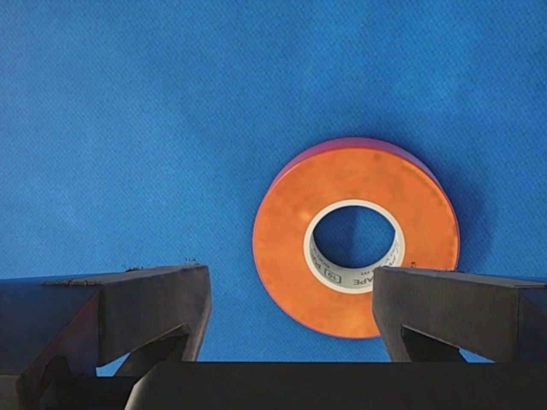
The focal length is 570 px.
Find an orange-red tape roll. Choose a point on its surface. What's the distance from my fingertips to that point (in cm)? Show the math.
Where the fingertips would meet: at (291, 280), depth ≈ 15.0 cm
Orange-red tape roll: at (353, 164), depth ≈ 19.5 cm
Forward = object depth − fingertip depth = 19.5 − 15.0 = 4.5 cm
Right of the fingertips ≈ 2.3 cm
Down from the fingertips ≈ -3.4 cm
Distance = √(forward² + right² + down²) = √(4.5² + 2.3² + (-3.4)²) = 6.1 cm
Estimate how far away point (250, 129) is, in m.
0.22
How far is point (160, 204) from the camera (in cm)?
23.0
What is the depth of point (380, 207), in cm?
19.8
